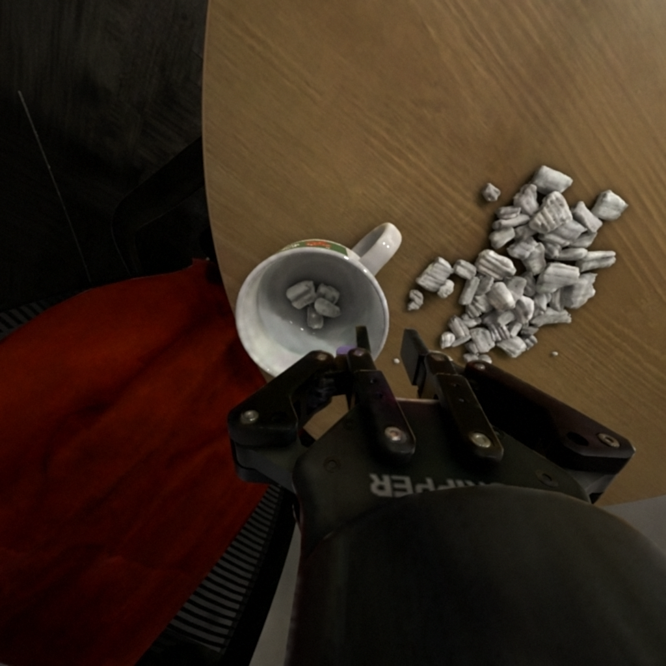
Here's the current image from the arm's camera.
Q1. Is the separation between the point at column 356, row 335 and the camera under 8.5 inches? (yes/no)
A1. Yes.

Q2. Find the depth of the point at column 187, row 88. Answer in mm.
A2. About 752 millimetres.

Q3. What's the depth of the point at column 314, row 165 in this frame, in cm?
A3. About 22.3 centimetres.

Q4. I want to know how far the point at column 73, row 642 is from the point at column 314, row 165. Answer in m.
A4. About 0.470 metres.

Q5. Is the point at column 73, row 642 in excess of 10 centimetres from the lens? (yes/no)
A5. Yes.

